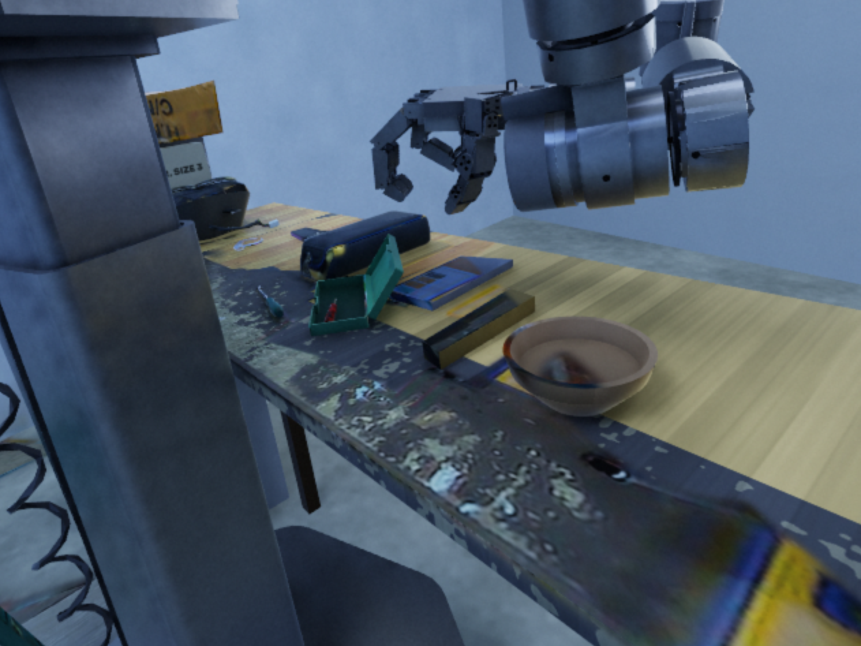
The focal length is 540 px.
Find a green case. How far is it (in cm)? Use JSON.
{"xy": [349, 314], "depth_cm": 67.0}
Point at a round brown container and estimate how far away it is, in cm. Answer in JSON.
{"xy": [557, 355], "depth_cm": 46.9}
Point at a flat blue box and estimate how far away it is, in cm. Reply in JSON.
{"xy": [446, 287], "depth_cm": 68.8}
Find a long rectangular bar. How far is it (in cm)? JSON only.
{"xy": [472, 328], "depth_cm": 55.5}
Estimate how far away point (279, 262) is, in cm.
91.4
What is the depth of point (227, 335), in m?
0.662
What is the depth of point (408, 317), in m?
0.646
